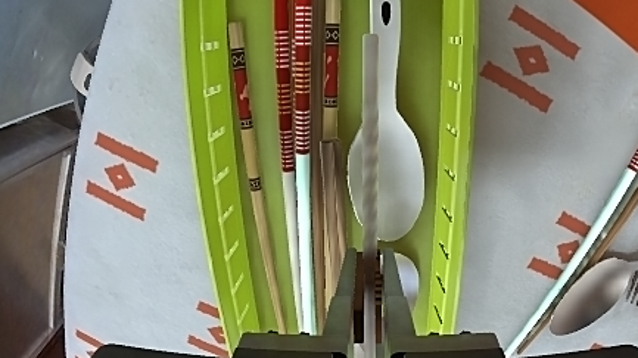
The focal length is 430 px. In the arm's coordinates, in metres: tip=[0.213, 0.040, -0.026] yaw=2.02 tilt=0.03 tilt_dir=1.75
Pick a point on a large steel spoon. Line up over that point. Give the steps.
Large steel spoon: pixel (606, 273)
Where the gripper would land: (367, 215)
Offset right in the image: about 0.153 m
Offset up in the image: about -0.051 m
Image right, in the arm's axes = (cos(yaw), sin(yaw)) = (cos(2.02), sin(2.02)) = (-0.434, 0.901)
Image up, in the arm's axes = (-sin(yaw), cos(yaw)) = (-0.901, -0.434)
Move = offset right * image right + offset up * image up = 0.153 * (-0.434, 0.901) + (-0.051) * (-0.901, -0.434) = (-0.020, 0.160) m
Goal = tip + move = (0.213, 0.040) + (-0.020, 0.160) = (0.193, 0.200) m
Length of the move = sqrt((-0.020)^2 + 0.160^2) = 0.161 m
Already lined up (within 0.02 m)? 0.161 >= 0.02, so no
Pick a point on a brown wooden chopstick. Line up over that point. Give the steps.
Brown wooden chopstick: pixel (317, 89)
Where the gripper would land: (367, 215)
Offset right in the image: about -0.023 m
Offset up in the image: about 0.061 m
Image right, in the arm's axes = (cos(yaw), sin(yaw)) = (cos(2.02), sin(2.02)) = (-0.434, 0.901)
Image up, in the arm's axes = (-sin(yaw), cos(yaw)) = (-0.901, -0.434)
Move = offset right * image right + offset up * image up = -0.023 * (-0.434, 0.901) + 0.061 * (-0.901, -0.434) = (-0.045, -0.047) m
Goal = tip + move = (0.213, 0.040) + (-0.045, -0.047) = (0.168, -0.007) m
Length of the move = sqrt((-0.045)^2 + (-0.047)^2) = 0.065 m
Already lined up (within 0.02 m)? 0.065 >= 0.02, so no
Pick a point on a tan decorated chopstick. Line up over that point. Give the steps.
Tan decorated chopstick: pixel (254, 183)
Where the gripper would land: (367, 215)
Offset right in the image: about -0.056 m
Offset up in the image: about 0.015 m
Image right, in the arm's axes = (cos(yaw), sin(yaw)) = (cos(2.02), sin(2.02)) = (-0.434, 0.901)
Image up, in the arm's axes = (-sin(yaw), cos(yaw)) = (-0.901, -0.434)
Move = offset right * image right + offset up * image up = -0.056 * (-0.434, 0.901) + 0.015 * (-0.901, -0.434) = (0.011, -0.057) m
Goal = tip + move = (0.213, 0.040) + (0.011, -0.057) = (0.224, -0.017) m
Length of the move = sqrt(0.011^2 + (-0.057)^2) = 0.058 m
Already lined up (within 0.02 m)? 0.058 >= 0.02, so no
